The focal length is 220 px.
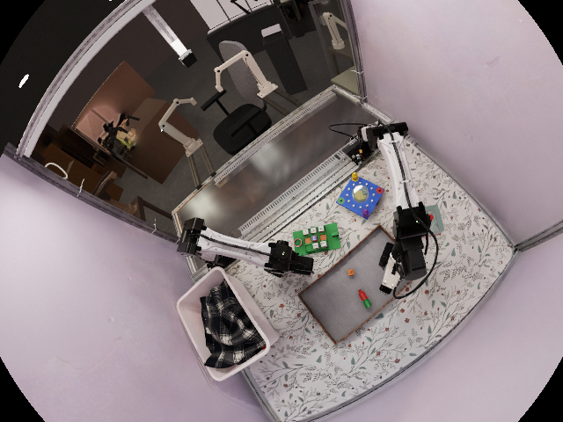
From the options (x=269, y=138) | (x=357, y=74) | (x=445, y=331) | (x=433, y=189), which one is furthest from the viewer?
(x=269, y=138)

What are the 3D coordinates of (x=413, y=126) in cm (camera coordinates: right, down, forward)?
(58.6, -37.8, 80.1)

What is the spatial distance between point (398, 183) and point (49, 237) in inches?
36.95

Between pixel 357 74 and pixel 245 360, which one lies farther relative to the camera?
pixel 357 74

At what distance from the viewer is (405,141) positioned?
826 mm

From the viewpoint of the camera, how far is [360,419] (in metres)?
0.410

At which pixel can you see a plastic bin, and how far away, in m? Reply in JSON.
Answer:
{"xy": [193, 323], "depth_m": 0.716}

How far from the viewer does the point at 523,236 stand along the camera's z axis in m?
0.453

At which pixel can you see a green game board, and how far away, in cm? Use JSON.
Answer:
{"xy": [334, 242], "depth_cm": 78.3}

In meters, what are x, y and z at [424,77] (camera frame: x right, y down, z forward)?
(0.498, -0.465, 0.546)

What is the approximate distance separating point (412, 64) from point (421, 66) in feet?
0.144

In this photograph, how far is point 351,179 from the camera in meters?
0.825

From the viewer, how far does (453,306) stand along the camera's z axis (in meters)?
0.536

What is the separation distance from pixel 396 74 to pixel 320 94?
1.720 ft

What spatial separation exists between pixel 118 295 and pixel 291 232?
68.1cm

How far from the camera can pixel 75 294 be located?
0.370m

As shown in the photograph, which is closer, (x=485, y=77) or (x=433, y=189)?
(x=485, y=77)

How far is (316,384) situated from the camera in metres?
0.603

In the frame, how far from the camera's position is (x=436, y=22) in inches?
13.04
